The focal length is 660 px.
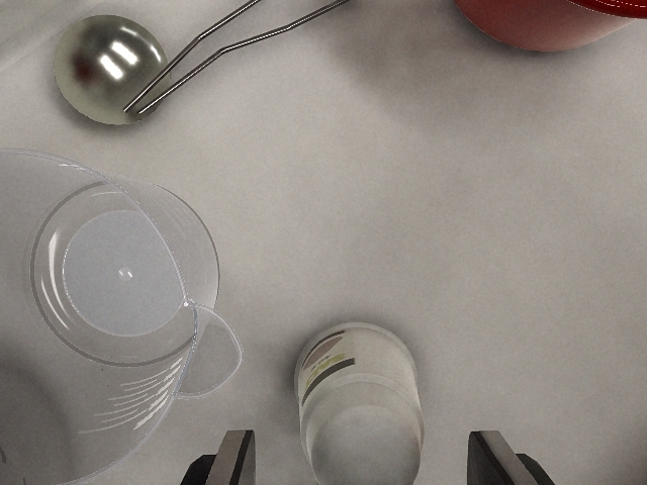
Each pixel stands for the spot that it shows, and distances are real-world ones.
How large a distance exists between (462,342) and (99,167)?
0.476 feet

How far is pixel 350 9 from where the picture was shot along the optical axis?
229 mm

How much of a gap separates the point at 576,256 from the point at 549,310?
2.2cm

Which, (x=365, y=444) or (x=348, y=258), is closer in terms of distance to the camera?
(x=365, y=444)

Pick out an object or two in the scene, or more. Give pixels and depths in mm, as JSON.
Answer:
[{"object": "small steel ladle", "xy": [127, 67], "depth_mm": 231}, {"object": "small shaker", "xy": [381, 359], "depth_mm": 204}]

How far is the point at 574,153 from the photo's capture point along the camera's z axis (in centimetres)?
23.3

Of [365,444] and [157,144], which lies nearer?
[365,444]

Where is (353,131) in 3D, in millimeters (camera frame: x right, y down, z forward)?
(11, -39, 233)

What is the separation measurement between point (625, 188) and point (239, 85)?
142 mm

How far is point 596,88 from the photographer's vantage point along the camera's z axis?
23.0 centimetres

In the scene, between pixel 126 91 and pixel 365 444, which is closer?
pixel 365 444

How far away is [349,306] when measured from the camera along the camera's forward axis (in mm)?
239

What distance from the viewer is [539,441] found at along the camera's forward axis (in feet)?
0.797

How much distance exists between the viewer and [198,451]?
0.802 ft

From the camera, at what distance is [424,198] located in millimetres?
235

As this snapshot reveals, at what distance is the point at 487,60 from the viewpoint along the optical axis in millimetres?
230

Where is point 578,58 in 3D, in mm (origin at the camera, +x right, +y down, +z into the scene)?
(89, -64, 230)

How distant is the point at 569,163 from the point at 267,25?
0.117 m
